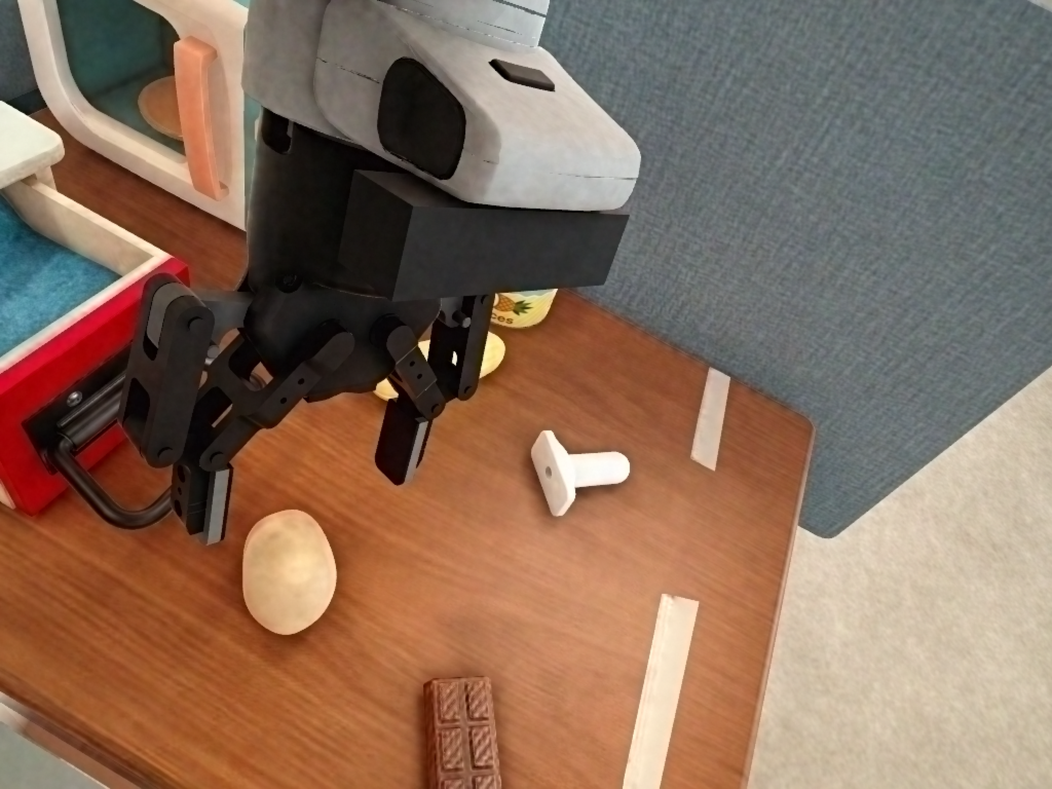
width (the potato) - 4.0 cm
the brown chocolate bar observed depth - 31.6 cm
